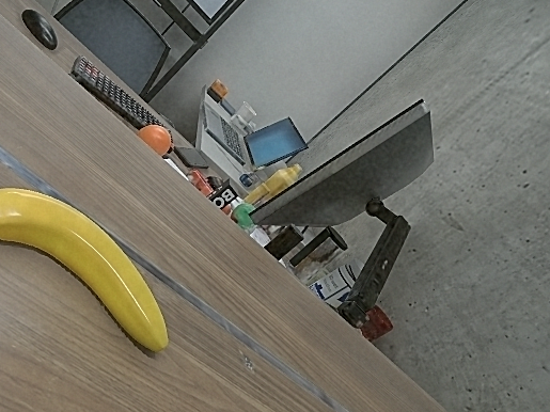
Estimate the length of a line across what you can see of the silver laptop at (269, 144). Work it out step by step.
Physical size ~ 21.3 cm
Edges: (248, 154), (298, 132)
Size in the image = sqrt((298 - 248)**2 + (154 - 132)**2) = 55 px
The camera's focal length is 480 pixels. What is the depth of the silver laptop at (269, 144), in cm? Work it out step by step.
Distance from the camera = focal length * physical size / size in the image = 480 * 21.3 / 55 = 185.9 cm
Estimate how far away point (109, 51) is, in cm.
183.1
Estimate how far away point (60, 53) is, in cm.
115.7
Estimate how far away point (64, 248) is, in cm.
33.9
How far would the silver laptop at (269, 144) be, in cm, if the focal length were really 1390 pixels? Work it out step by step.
Distance from the camera = focal length * physical size / size in the image = 1390 * 21.3 / 55 = 538.3 cm
